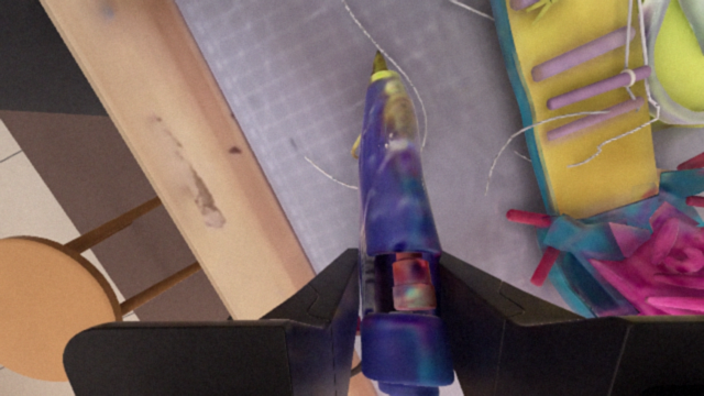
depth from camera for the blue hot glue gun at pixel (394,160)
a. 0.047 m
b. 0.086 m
b

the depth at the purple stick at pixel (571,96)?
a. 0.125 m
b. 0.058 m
a

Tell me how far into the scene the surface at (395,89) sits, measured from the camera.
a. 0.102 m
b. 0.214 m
a

